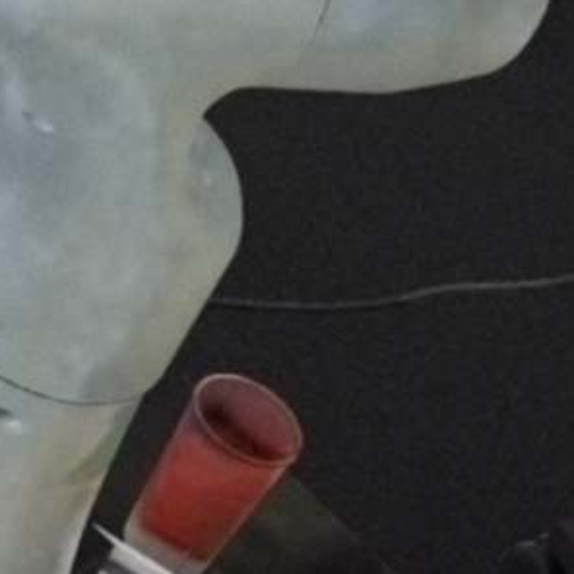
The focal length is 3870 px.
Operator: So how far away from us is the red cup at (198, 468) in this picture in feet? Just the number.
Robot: 5.7
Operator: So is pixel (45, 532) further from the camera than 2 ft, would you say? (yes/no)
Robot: yes
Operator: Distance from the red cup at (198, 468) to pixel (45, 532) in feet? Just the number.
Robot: 0.6
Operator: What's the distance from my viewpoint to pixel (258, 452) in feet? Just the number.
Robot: 5.8
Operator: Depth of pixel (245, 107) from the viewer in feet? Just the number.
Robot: 11.4
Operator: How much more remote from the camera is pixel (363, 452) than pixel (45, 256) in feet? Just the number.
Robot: 5.7
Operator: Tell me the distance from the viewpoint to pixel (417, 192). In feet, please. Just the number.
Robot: 11.5
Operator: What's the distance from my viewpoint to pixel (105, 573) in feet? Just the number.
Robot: 5.5
